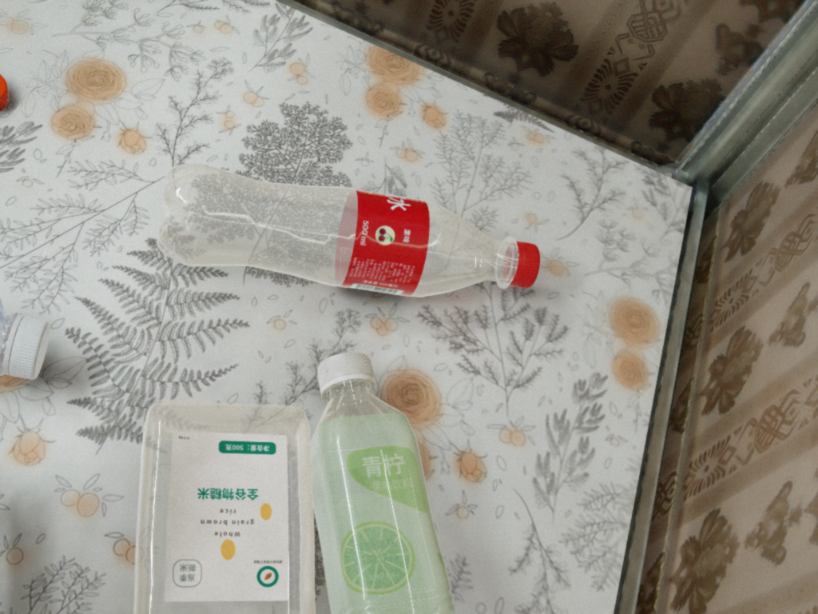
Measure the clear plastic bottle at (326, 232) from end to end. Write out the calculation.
Physical size ≈ 22.6 cm
Endpoints: (161, 209), (523, 260)
Apparent size = sqrt((523 - 161)^2 + (260 - 209)^2) = 366 px
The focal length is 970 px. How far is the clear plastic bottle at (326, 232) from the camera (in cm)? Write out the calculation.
Distance = focal length * physical size / apparent size = 970 * 22.6 / 366 = 59.9 cm
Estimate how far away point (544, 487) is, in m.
0.597
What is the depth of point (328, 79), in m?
0.718
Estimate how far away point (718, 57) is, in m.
0.741
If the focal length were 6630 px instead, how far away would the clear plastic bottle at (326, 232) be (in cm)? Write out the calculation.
Distance = focal length * physical size / apparent size = 6630 * 22.6 / 366 = 409.4 cm
